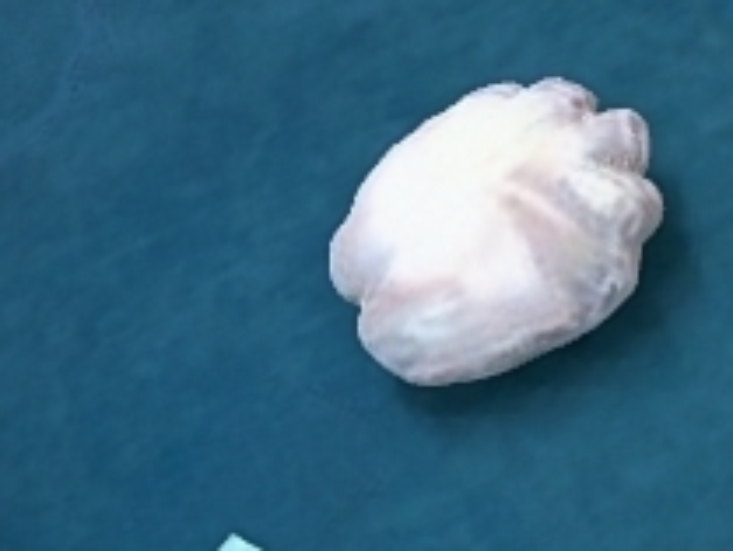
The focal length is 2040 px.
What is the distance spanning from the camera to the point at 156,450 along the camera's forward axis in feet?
2.720

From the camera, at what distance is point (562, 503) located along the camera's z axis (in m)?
0.749

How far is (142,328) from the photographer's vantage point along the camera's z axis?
34.52 inches

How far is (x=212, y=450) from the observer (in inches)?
32.27

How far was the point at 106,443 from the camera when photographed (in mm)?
840

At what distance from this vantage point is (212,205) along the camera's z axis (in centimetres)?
91.2

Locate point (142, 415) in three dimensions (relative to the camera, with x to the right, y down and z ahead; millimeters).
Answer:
(-93, 58, 844)

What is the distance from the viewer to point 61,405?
86.2cm

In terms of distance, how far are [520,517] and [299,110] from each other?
262 mm

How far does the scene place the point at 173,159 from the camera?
3.084 feet

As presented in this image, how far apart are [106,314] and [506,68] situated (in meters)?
0.207

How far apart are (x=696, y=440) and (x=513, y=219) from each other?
0.351 feet

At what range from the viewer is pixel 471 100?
820 mm

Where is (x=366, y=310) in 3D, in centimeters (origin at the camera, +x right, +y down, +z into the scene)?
(0.0, 1.4, 78.2)

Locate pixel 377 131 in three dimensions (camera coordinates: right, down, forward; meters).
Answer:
(0.005, -0.064, 0.909)
